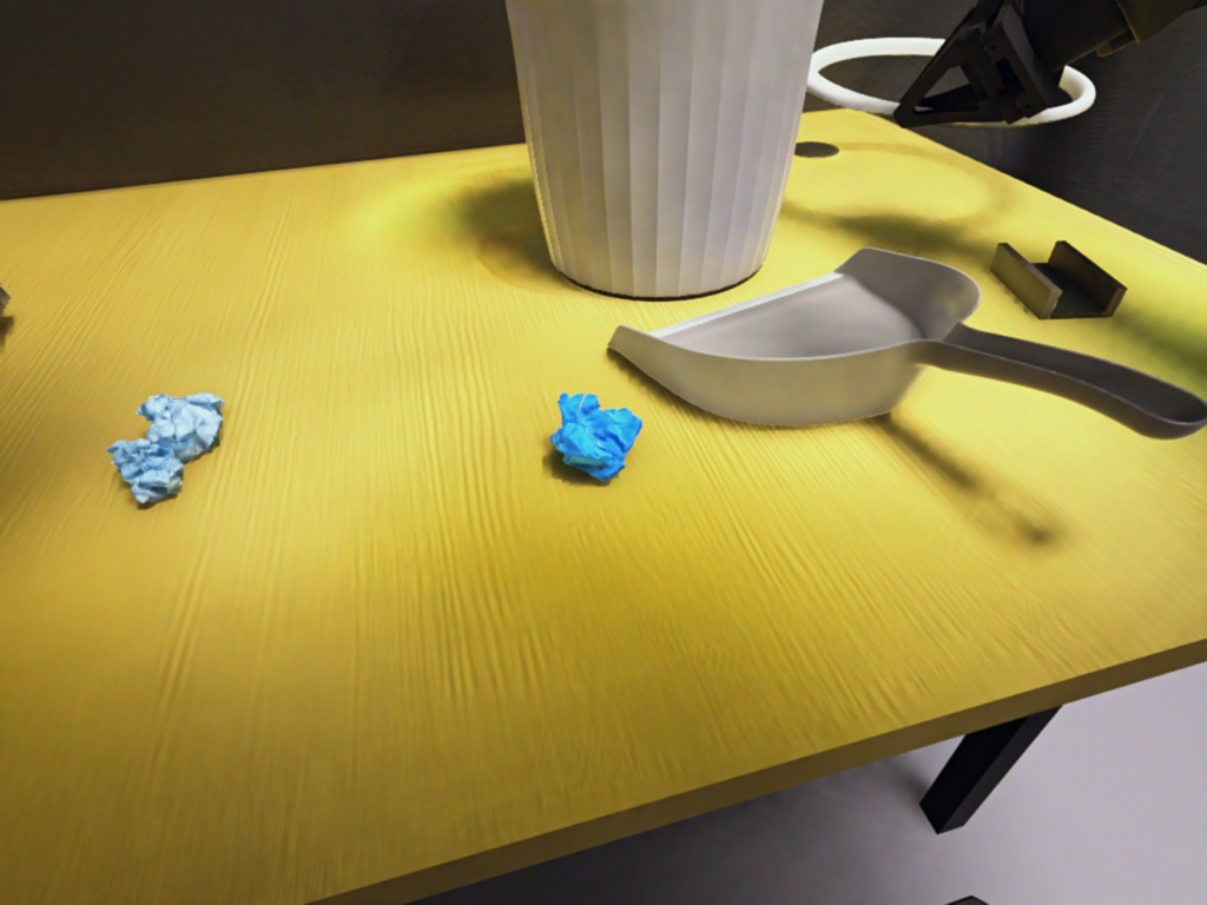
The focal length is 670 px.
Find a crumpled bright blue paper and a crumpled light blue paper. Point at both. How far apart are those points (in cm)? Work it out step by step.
Crumpled bright blue paper: at (597, 451), depth: about 33.6 cm
Crumpled light blue paper: at (160, 469), depth: about 35.7 cm
Offset across the image: about 23.4 cm
Depth offset = 35.7 - 33.6 = 2.1 cm
Total distance = sqrt(offset across the image^2 + depth offset^2) = sqrt(23.4^2 + 2.1^2) = 23.5 cm
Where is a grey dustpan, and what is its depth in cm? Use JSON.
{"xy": [907, 309], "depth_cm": 47.0}
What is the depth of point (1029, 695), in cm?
26.4
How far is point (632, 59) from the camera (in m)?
0.39
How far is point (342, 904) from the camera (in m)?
0.22
